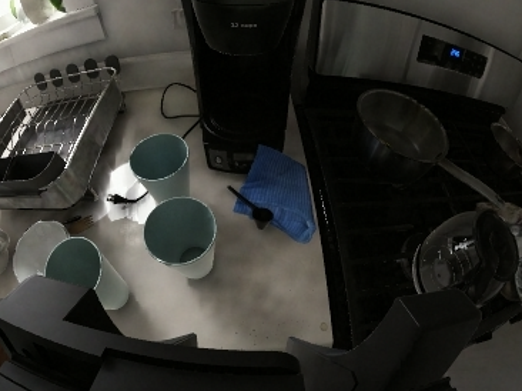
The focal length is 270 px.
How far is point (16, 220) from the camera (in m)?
0.455
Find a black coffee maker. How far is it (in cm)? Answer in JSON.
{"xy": [226, 43], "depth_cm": 34.4}
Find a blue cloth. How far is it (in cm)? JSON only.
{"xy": [290, 186], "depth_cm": 48.8}
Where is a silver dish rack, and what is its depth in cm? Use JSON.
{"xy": [69, 137], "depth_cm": 56.1}
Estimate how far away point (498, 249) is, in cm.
22.6
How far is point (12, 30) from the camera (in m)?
0.470
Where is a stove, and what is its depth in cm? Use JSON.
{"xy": [352, 287], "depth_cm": 34.5}
